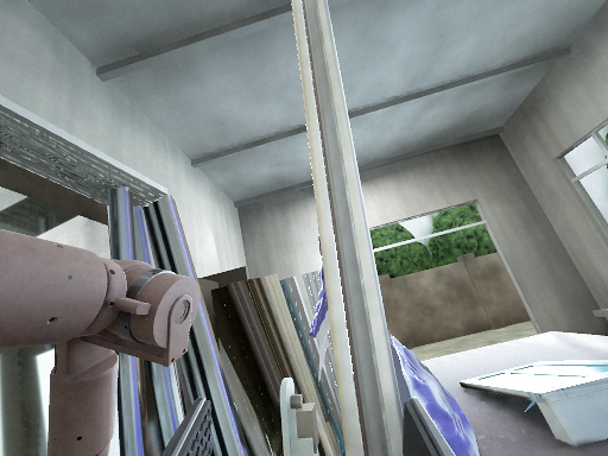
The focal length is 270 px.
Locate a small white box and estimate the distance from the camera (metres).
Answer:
(580,394), 0.577 metres

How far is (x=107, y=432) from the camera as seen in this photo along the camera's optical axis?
1.227 feet

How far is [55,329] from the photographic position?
22.7cm

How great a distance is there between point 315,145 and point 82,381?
0.410 meters

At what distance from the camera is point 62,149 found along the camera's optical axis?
1.050 meters

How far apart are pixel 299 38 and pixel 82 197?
1663mm

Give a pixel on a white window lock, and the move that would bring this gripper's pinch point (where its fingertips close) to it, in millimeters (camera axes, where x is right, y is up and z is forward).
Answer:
(305, 418), offset (0, -31, 48)

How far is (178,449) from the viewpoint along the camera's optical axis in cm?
9.1

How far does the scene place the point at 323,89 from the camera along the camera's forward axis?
233mm

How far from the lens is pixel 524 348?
4.345ft

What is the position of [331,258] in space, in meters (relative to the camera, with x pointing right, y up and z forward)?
(0.017, -0.018, 0.163)

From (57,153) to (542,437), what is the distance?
1.779 meters

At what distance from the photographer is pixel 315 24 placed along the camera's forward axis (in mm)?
259

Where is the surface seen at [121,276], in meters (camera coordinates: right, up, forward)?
(-0.201, -0.053, 0.294)

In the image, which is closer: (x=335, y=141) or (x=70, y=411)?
(x=335, y=141)

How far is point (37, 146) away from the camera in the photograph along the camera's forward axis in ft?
3.324

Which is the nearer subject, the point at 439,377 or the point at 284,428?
the point at 284,428

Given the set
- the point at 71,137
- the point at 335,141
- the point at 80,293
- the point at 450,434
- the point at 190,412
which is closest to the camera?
the point at 190,412

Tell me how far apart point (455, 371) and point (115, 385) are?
1362mm
